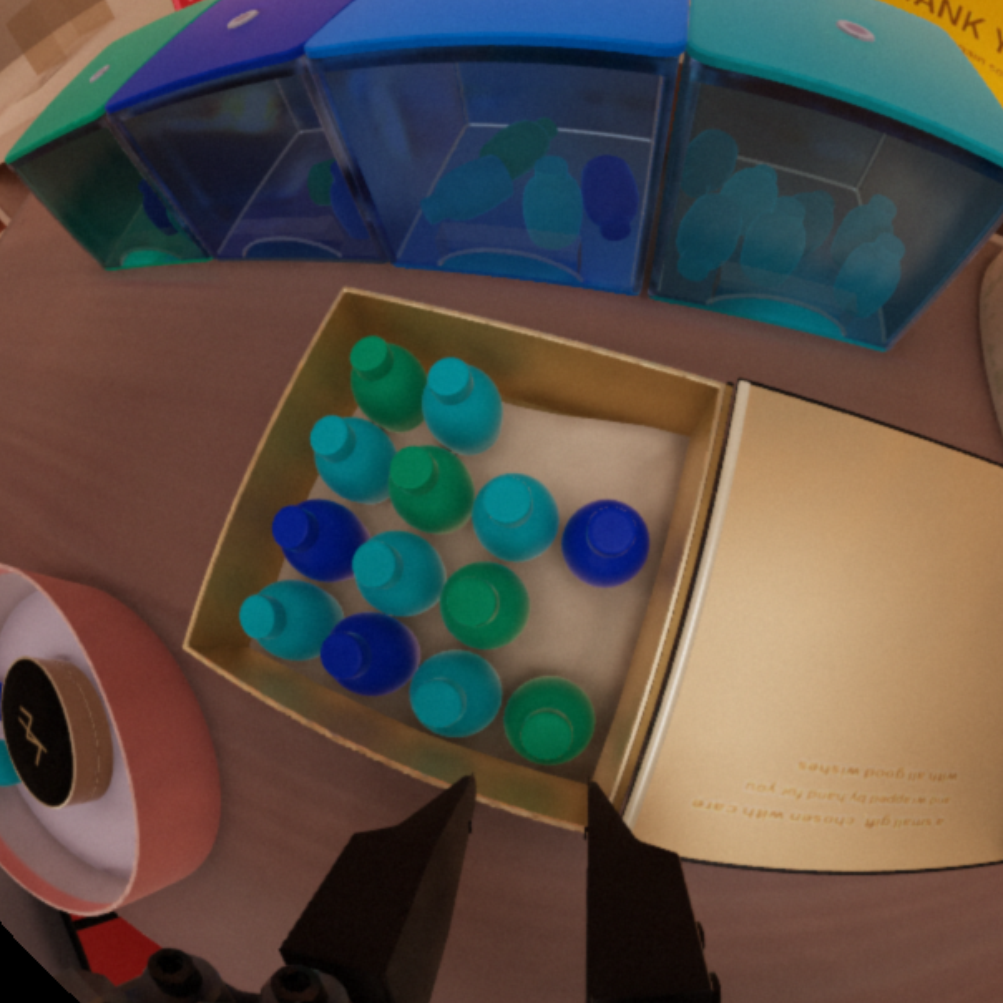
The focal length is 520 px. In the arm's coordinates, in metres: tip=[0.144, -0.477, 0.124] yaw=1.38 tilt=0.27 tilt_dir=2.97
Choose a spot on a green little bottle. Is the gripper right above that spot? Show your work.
Green little bottle: pixel (440, 499)
Going straight down, the gripper lands at: (537, 757)
Error right in the image ≈ -0.030 m
Error up in the image ≈ 0.071 m
Image right, in the arm's axes = (cos(yaw), sin(yaw)) = (cos(1.38), sin(1.38)) = (0.190, 0.982)
Image up, in the arm's axes = (-sin(yaw), cos(yaw)) = (-0.982, 0.190)
Move = error right · image right + error up · image up = -0.030 · (0.190, 0.982) + 0.071 · (-0.982, 0.190) = (-0.075, -0.016) m
Target = tip + move = (0.144, -0.477) + (-0.075, -0.016) = (0.069, -0.493) m
Length of the move = √((-0.075)² + (-0.016)²) = 0.077 m
Lined up (within 0.02 m)? 0.077 ≥ 0.02, so no
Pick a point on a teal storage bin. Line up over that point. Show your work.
Teal storage bin: pixel (851, 138)
Going straight down, the gripper lands at: (537, 757)
Error right in the image ≈ 0.091 m
Error up in the image ≈ 0.160 m
Image right, in the arm's axes = (cos(yaw), sin(yaw)) = (cos(1.38), sin(1.38)) = (0.190, 0.982)
Image up, in the arm's axes = (-sin(yaw), cos(yaw)) = (-0.982, 0.190)
Move = error right · image right + error up · image up = 0.091 · (0.190, 0.982) + 0.160 · (-0.982, 0.190) = (-0.140, 0.120) m
Target = tip + move = (0.144, -0.477) + (-0.140, 0.120) = (0.004, -0.357) m
Length of the move = √((-0.140)² + 0.120²) = 0.184 m
Lined up already (within 0.02 m)? 0.184 ≥ 0.02, so no
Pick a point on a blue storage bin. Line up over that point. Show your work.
Blue storage bin: pixel (553, 143)
Going straight down, the gripper lands at: (537, 757)
Error right in the image ≈ 0.003 m
Error up in the image ≈ 0.177 m
Image right, in the arm's axes = (cos(yaw), sin(yaw)) = (cos(1.38), sin(1.38)) = (0.190, 0.982)
Image up, in the arm's axes = (-sin(yaw), cos(yaw)) = (-0.982, 0.190)
Move = error right · image right + error up · image up = 0.003 · (0.190, 0.982) + 0.177 · (-0.982, 0.190) = (-0.173, 0.037) m
Target = tip + move = (0.144, -0.477) + (-0.173, 0.037) = (-0.029, -0.440) m
Length of the move = √((-0.173)² + 0.037²) = 0.177 m
Lined up already (within 0.02 m)? 0.177 ≥ 0.02, so no
